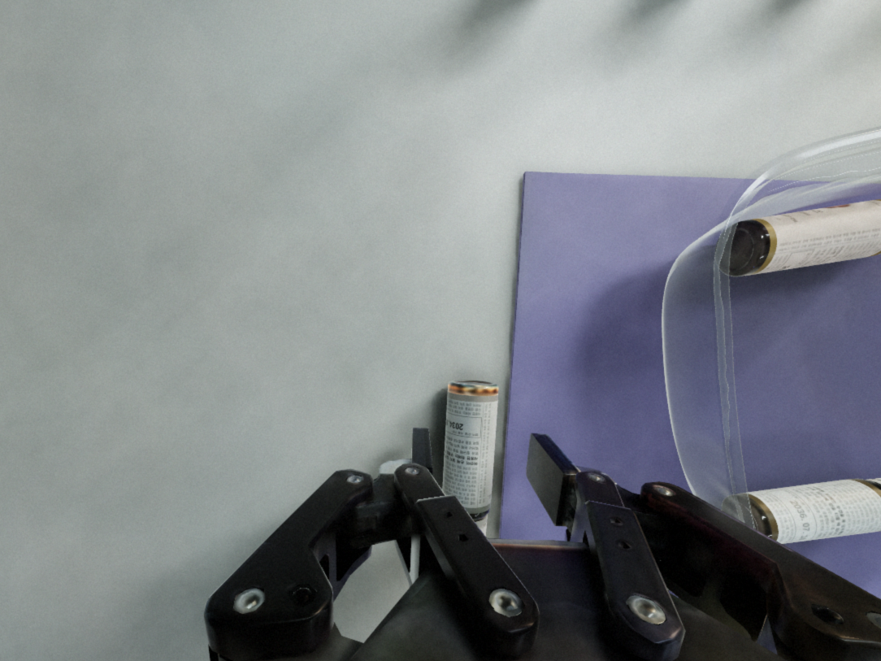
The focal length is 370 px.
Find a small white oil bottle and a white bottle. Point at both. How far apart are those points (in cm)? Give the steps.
Small white oil bottle: pixel (459, 470), depth ≈ 16.9 cm
White bottle: pixel (788, 245), depth ≈ 15.2 cm
Gap in the image plane ≈ 16.5 cm
Depth gap = 16.9 - 15.2 = 1.7 cm
Distance = √(gap in the image plane² + depth gap²) = √(16.5² + 1.7²) = 16.6 cm
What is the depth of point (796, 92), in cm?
17.2
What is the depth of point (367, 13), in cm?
16.9
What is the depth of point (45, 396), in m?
0.189
